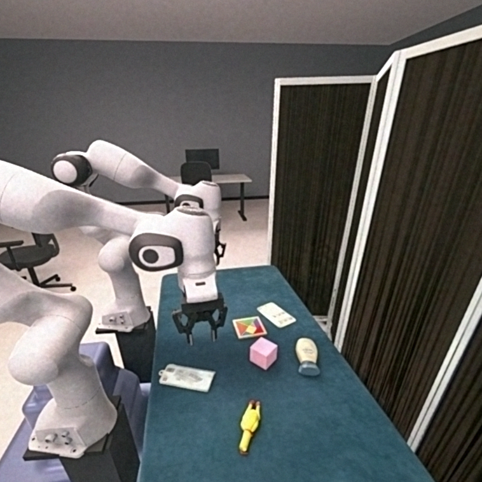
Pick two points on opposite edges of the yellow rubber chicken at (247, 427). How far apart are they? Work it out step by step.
Actual size ≈ 14.4 cm
Endpoints: (240, 451), (256, 403)
Size in the image = √((256 - 240)² + (451 - 403)²) = 51 px
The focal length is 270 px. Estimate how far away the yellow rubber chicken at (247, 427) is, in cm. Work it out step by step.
Distance = focal length · actual size / size in the image = 270 · 14.4 / 51 = 76.2 cm
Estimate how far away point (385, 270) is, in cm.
120.8
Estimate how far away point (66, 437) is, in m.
0.717
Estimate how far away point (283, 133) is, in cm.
159.7
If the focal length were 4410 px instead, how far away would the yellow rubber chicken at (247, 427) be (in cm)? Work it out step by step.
Distance = focal length · actual size / size in the image = 4410 · 14.4 / 51 = 1245.2 cm
